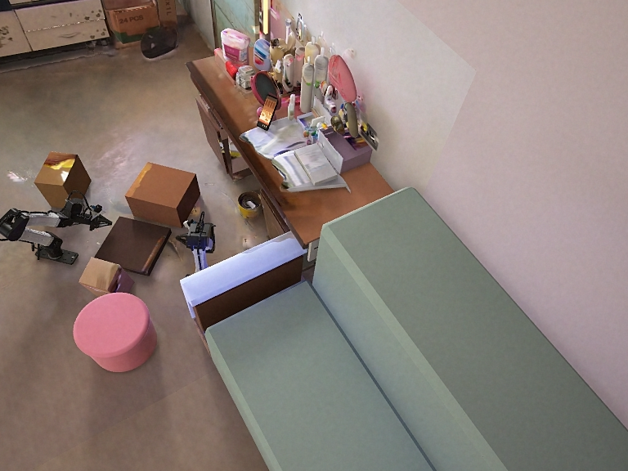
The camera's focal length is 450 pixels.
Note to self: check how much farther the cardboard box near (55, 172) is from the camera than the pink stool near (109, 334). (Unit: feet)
1.6 feet.

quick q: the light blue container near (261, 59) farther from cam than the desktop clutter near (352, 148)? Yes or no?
Yes.

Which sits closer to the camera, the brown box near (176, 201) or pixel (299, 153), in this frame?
Pixel (299, 153).

